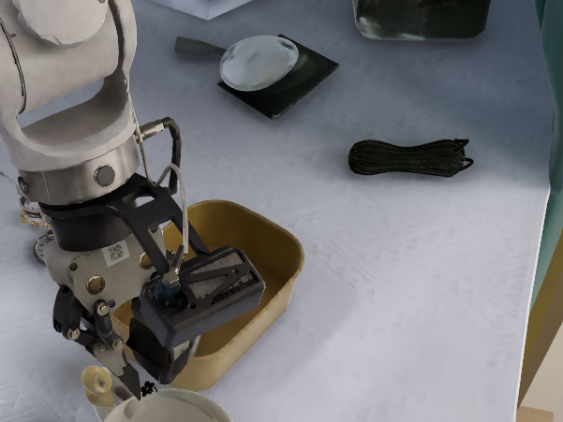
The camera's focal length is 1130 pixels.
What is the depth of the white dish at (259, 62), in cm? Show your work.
Actual size: about 8.1 cm
Edge pixels: (223, 79), (293, 43)
Apparent size = sqrt((293 - 223)^2 + (79 - 43)^2) = 79 px
Depth = focal length * actual size / apparent size = 1130 * 8.1 / 79 = 115.9 cm
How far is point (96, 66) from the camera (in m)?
0.66
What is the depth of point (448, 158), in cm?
106.7
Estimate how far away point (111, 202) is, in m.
0.68
